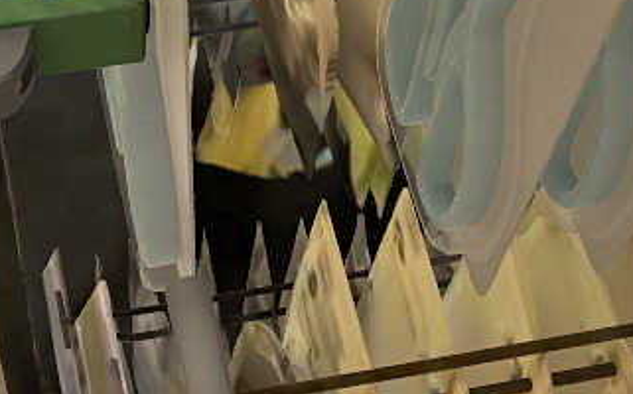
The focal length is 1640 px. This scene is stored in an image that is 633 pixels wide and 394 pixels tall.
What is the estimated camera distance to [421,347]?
1.977 feet

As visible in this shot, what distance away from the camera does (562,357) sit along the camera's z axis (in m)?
0.634

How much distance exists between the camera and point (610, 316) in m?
0.591

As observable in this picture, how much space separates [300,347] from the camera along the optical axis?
65.4cm

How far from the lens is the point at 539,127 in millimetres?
400

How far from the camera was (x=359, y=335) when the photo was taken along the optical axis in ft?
1.878

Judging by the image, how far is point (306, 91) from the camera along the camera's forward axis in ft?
2.342

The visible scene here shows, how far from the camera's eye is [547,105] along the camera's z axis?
391mm

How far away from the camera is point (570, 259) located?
24.13 inches
